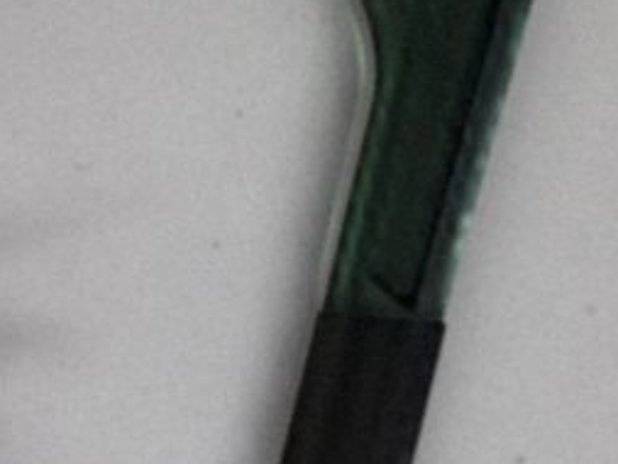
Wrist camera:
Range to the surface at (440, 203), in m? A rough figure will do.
About 0.25 metres
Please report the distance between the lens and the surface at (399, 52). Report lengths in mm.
About 250 millimetres
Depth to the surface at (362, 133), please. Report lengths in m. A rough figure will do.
About 0.25 metres
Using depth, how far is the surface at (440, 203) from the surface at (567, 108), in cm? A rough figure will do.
About 4 centimetres
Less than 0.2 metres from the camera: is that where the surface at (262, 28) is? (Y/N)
N
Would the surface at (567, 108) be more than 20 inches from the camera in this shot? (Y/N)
N
